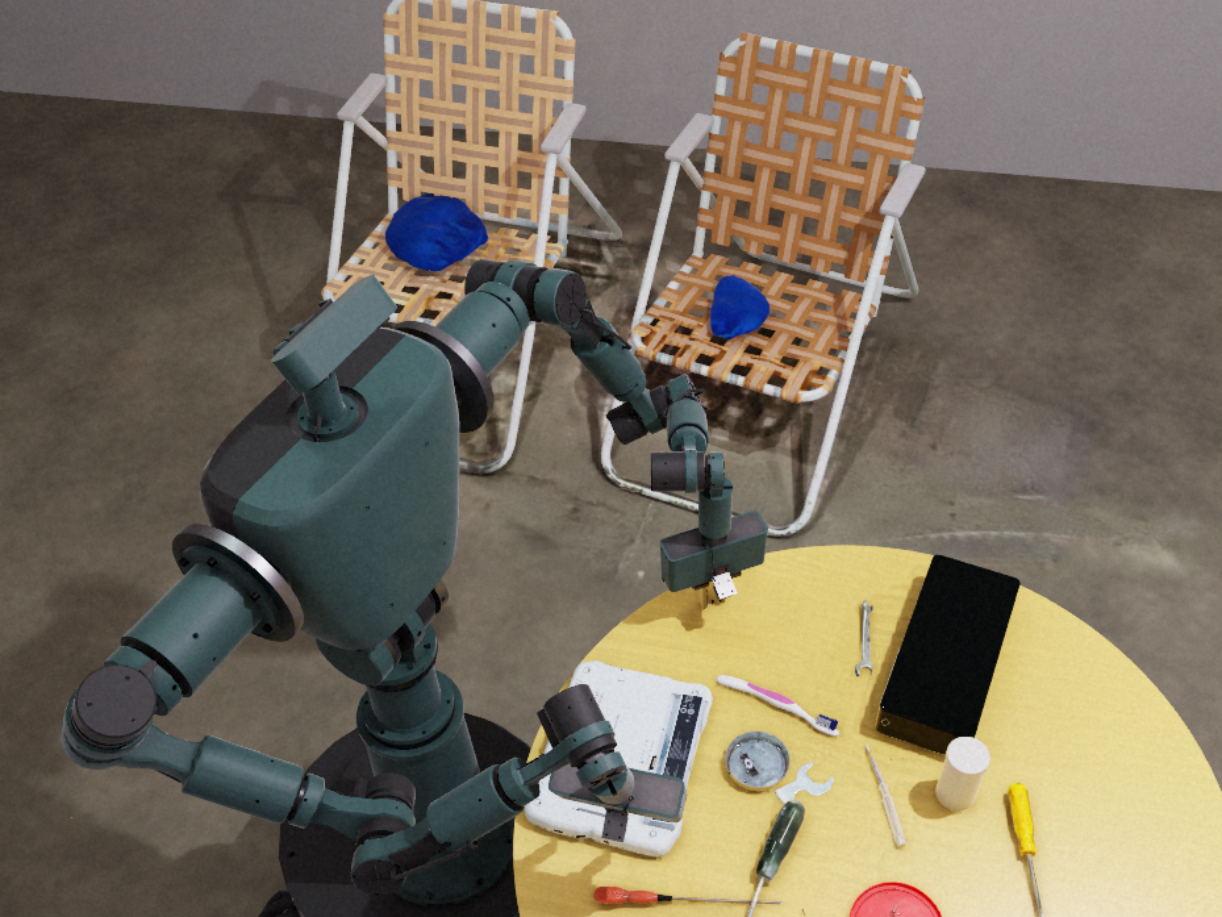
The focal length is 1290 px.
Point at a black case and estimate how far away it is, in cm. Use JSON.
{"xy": [951, 592], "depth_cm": 189.5}
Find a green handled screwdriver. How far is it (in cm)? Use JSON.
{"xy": [785, 817], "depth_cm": 169.2}
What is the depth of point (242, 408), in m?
3.308
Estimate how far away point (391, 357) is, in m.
1.523
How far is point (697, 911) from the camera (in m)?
1.641
